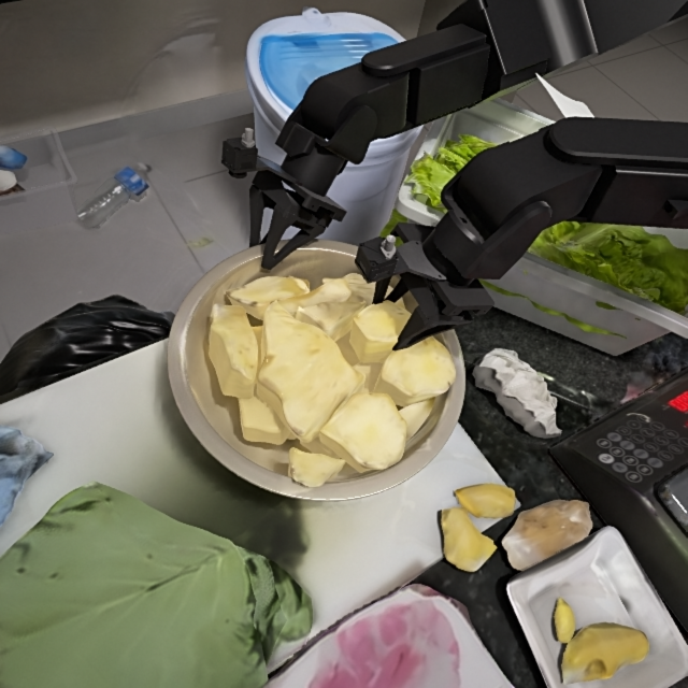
**Question:** Tell me which of the surface at (x=259, y=142) and the green leaf at (x=268, y=605) sits nearer to the lens. Return JSON.
**Answer:** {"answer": "green leaf at (x=268, y=605)"}

**Question:** For this image, determine the depth of the surface at (x=473, y=1). Give it in cm. Return JSON.
**Answer:** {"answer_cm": 59.9}

**Question:** camera to the ginger root at (x=528, y=540) distance pls
Give it in cm. Return JSON.
**Answer:** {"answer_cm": 58.4}

**Question:** In terms of distance to the camera, which is greater: the surface at (x=407, y=237) or the surface at (x=89, y=435)? Return JSON.
**Answer:** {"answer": "surface at (x=89, y=435)"}

**Question:** Based on this photo, what's the distance between the ginger root at (x=528, y=540) and the pale yellow chunk at (x=364, y=338) in cm? Return JSON.
**Answer:** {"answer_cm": 28.1}

**Question:** Does the pale yellow chunk at (x=364, y=338) lie beyond 100 cm of the camera? Return JSON.
**Answer:** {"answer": false}

